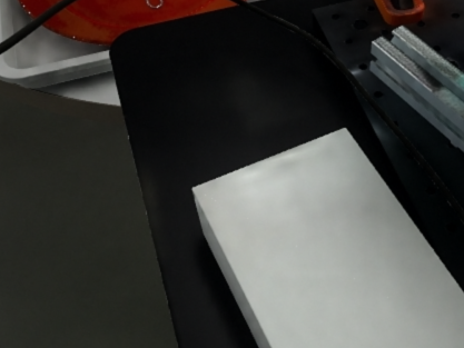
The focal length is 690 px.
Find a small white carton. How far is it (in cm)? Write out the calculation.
Location: (351, 264)
Endpoints: (257, 343), (436, 253)
Span in pixels = √((436 − 257)² + (343 − 253)²) = 200 px
Physical span ≈ 9.0 cm
Distance from the camera = focal length × physical span ÷ span in pixels = 690 × 9.0 ÷ 200 = 31.1 cm
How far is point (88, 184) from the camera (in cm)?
149.1
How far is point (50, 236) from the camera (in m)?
1.41
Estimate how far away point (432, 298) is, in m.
0.30
